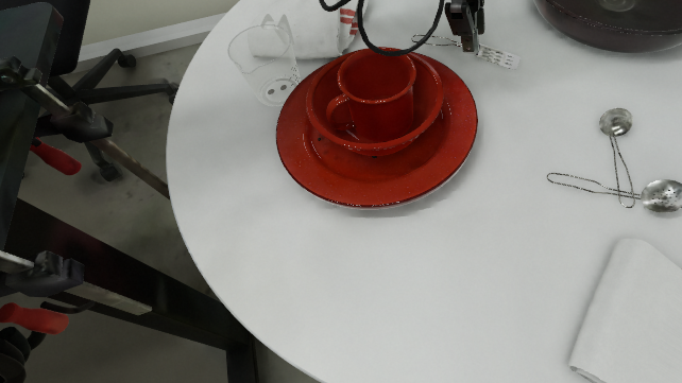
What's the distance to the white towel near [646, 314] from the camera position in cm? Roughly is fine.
It's roughly 33 centimeters from the lens.
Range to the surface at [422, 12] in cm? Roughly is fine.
The surface at [422, 12] sits about 64 centimeters away.
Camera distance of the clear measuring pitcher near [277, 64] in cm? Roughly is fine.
About 52 centimeters from the camera.
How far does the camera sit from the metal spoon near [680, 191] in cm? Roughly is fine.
Roughly 38 centimeters.
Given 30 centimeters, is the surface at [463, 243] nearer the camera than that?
no
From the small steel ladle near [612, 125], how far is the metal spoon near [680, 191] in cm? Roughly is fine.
11 centimeters or so.
